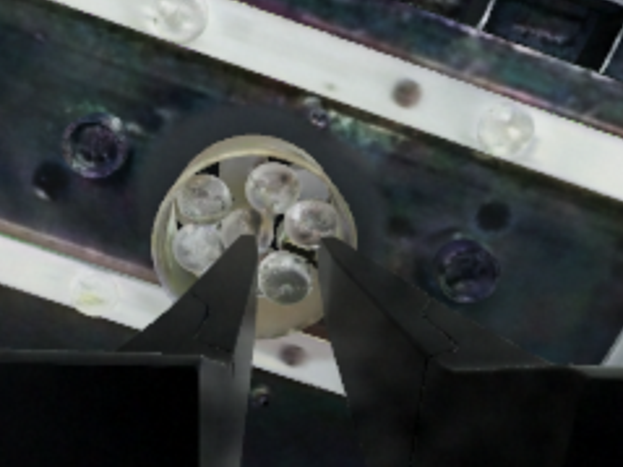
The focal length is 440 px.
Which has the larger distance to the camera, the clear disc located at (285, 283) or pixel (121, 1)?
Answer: clear disc located at (285, 283)
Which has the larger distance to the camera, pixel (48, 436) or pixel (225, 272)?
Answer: pixel (225, 272)
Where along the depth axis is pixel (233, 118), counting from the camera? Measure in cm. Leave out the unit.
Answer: 12.6
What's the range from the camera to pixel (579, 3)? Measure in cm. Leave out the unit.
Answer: 13.5
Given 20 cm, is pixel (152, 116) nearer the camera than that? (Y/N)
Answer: Y
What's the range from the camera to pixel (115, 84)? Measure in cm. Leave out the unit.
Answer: 11.6
